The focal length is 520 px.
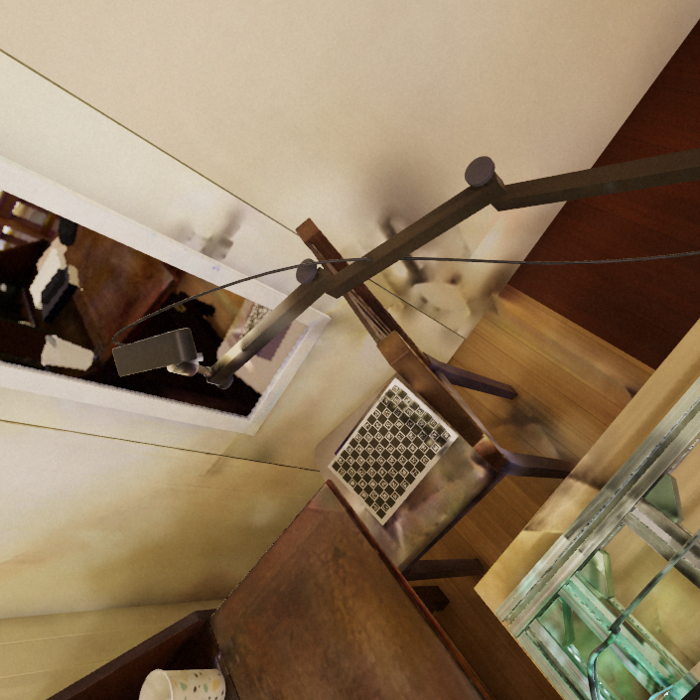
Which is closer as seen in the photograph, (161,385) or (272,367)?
(161,385)

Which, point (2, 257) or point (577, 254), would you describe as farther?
point (577, 254)

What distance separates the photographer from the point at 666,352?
1315mm

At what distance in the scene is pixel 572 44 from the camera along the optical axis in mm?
1289

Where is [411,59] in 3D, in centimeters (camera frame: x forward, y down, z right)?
(107.3, -60.7, 12.9)

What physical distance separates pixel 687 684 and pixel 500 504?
106.2 centimetres

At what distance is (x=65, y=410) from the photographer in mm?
1070

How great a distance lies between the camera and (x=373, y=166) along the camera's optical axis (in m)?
1.16

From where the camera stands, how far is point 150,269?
99.2 cm

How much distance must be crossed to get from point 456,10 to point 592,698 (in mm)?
1197

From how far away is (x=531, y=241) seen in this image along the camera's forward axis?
1.63 meters

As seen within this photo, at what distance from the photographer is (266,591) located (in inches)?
35.22

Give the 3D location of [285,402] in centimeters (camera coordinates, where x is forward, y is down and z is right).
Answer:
(140.6, 14.3, -17.4)

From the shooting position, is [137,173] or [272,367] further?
[272,367]

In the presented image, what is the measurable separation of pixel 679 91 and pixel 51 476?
1940mm

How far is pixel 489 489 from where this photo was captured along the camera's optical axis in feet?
3.63

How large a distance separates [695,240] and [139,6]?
4.499 feet
